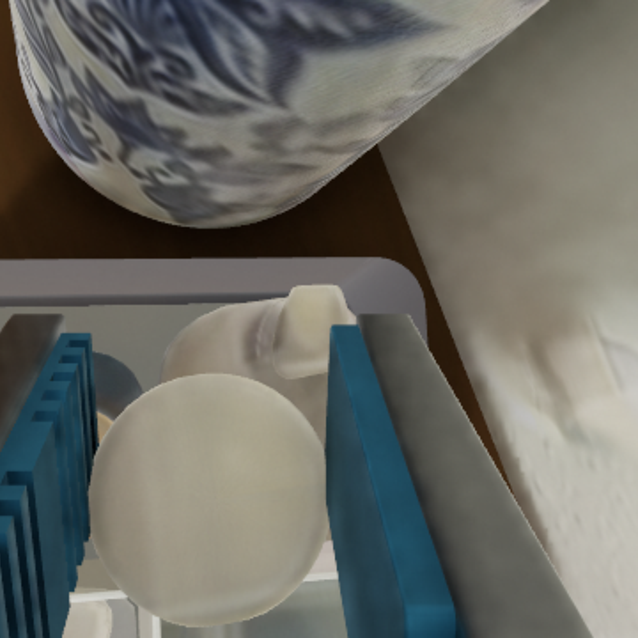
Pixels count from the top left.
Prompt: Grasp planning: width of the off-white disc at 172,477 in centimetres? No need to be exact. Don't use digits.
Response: Three centimetres

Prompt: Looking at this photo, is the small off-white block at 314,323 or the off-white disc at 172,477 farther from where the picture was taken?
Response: The small off-white block

